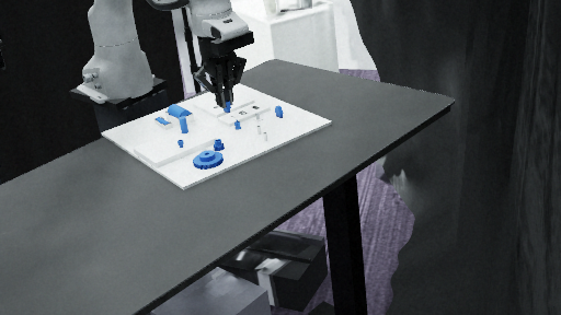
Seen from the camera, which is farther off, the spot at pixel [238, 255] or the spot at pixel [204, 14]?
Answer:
the spot at pixel [238, 255]
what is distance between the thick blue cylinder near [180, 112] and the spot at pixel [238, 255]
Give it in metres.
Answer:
approximately 0.76 metres
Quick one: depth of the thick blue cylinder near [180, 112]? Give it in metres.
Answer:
approximately 1.70 metres
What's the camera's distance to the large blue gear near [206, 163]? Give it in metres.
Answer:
approximately 1.49 metres
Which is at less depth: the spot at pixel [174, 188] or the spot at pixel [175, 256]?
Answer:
the spot at pixel [175, 256]
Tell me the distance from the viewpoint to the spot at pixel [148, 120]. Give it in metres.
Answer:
approximately 1.75 metres
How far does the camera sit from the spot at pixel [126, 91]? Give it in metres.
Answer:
approximately 1.87 metres
